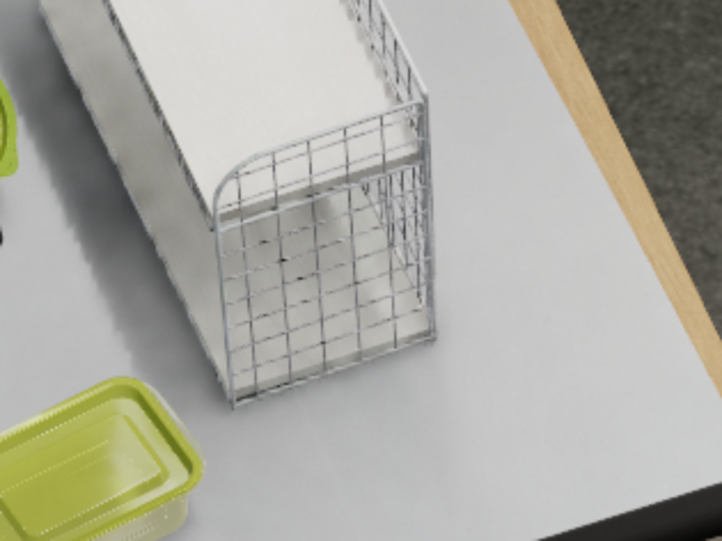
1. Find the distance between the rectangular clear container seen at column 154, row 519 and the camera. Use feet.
The rectangular clear container seen at column 154, row 519 sits about 14.4 ft away.
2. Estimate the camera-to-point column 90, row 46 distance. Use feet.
Looks like 15.3 ft.
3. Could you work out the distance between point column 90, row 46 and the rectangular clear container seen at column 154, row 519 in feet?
Estimated: 1.4 ft.
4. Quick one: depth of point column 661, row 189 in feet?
I'd say 17.7 ft.
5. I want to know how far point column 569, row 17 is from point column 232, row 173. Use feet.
approx 4.2 ft
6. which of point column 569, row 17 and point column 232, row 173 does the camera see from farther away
It's point column 569, row 17.
